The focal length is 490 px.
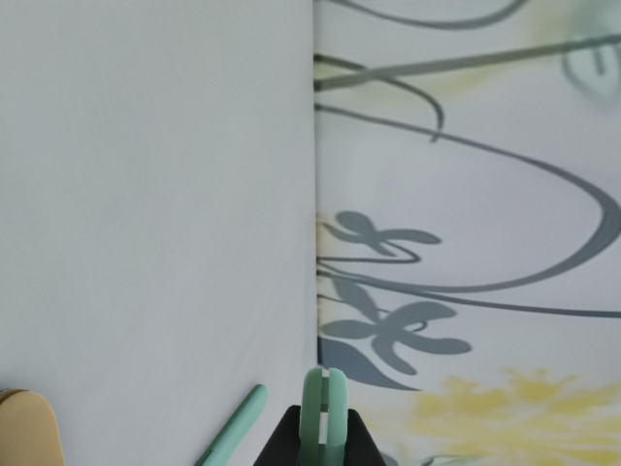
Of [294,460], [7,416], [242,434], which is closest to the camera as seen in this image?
[294,460]

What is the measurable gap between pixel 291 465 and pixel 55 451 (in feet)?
0.326

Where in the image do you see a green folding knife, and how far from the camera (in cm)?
(314, 396), 8.8 cm

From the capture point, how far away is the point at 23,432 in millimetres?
128

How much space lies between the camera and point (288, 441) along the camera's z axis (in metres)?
0.086

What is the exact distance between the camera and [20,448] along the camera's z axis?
5.06 inches

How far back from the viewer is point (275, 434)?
0.089 meters

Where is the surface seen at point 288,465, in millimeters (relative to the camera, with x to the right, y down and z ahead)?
(-3, 37, 78)

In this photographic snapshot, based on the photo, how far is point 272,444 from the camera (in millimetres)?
85

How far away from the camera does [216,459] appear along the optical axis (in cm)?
27.4

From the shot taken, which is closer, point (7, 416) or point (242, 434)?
point (7, 416)

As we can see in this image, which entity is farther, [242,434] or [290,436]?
[242,434]

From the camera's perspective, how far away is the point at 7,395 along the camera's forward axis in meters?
0.127

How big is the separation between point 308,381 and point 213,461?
0.211 meters

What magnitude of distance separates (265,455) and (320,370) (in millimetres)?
19

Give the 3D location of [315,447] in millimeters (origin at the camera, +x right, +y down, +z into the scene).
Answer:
(1, 37, 85)

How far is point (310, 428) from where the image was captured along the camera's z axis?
8.6 cm
